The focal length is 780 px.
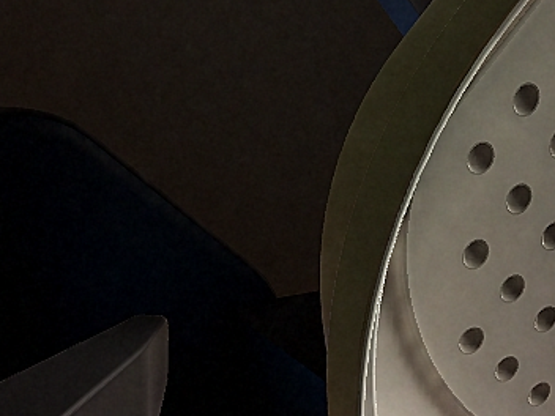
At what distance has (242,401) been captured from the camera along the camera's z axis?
0.91 meters

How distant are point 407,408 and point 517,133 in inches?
2.68

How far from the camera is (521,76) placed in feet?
0.52

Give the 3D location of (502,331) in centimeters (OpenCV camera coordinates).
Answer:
(5.3, 2.9, 18.3)

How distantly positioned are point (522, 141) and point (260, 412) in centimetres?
73.5

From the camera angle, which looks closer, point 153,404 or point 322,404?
point 153,404

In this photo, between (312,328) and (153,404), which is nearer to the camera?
(153,404)

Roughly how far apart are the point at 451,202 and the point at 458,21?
2.63 inches

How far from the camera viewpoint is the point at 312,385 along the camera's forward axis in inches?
28.36

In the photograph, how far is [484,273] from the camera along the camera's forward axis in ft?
0.57

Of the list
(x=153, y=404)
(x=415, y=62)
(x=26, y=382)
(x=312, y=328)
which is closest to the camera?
(x=26, y=382)

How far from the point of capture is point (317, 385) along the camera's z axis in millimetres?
711

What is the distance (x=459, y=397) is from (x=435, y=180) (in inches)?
2.28

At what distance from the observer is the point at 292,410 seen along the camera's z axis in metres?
0.77

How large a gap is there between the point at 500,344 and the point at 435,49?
0.10 meters

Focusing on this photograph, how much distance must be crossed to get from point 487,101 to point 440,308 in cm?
4.7

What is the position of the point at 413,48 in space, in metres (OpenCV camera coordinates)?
(0.022, -0.026, 0.125)

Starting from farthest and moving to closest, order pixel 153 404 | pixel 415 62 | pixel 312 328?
pixel 312 328 → pixel 415 62 → pixel 153 404

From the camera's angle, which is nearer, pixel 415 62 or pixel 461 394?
pixel 415 62

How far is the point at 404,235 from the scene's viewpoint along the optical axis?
0.529 feet

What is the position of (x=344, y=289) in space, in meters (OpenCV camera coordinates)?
(0.009, 0.011, 0.108)

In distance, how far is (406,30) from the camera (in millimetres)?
385

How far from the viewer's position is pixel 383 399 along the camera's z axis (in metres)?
0.17
